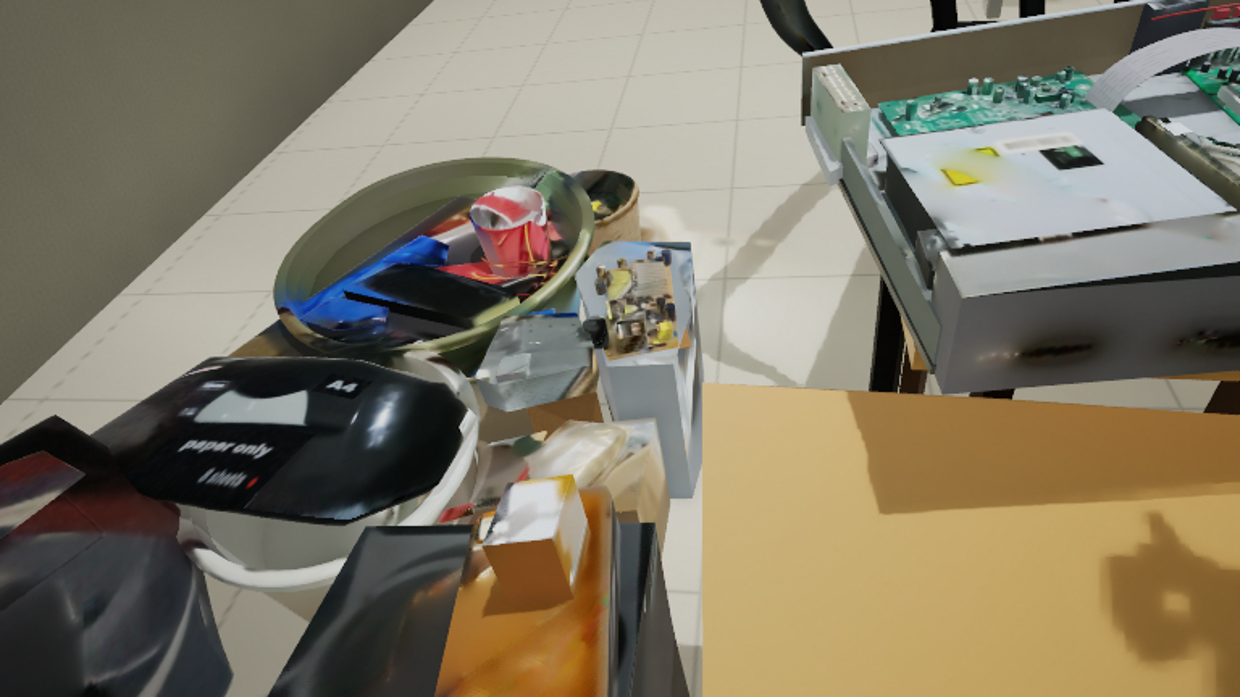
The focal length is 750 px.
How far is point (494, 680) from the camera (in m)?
0.367
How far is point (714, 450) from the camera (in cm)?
49.7
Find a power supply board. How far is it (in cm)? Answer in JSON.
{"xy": [649, 292], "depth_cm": 89.1}
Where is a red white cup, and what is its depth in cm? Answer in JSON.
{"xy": [507, 236], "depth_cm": 94.8}
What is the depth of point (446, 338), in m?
0.894
